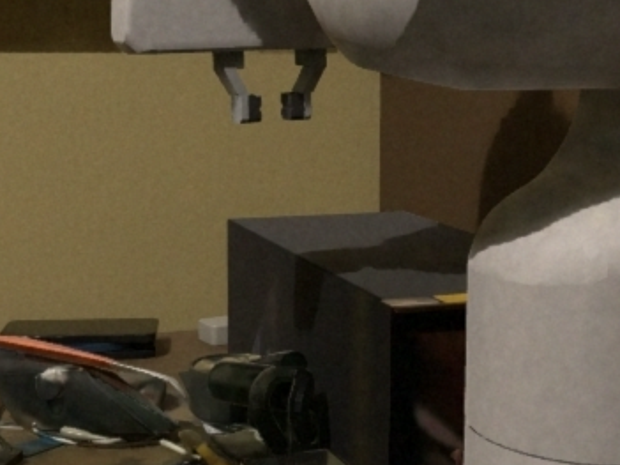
What's the camera's distance to the point at (x=46, y=243)? [inches]
Answer:
52.1
Where along the depth axis is the point at (x=371, y=356), counting from the camera? [inches]
Answer:
31.2
Range to the point at (x=384, y=455)? [inches]
Answer:
30.7
how far the point at (x=184, y=319) from the point at (x=311, y=271)
[inches]
Answer:
20.1
